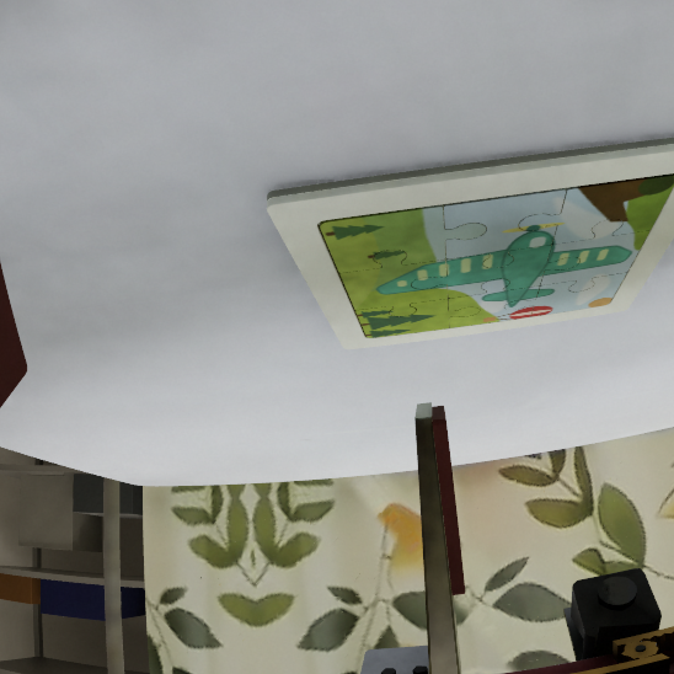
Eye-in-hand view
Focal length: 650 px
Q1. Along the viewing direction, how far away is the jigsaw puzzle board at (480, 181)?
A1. approx. 131 mm

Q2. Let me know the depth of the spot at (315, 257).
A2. approx. 161 mm

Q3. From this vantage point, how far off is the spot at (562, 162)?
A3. approx. 127 mm

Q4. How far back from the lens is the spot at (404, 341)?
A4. approx. 231 mm

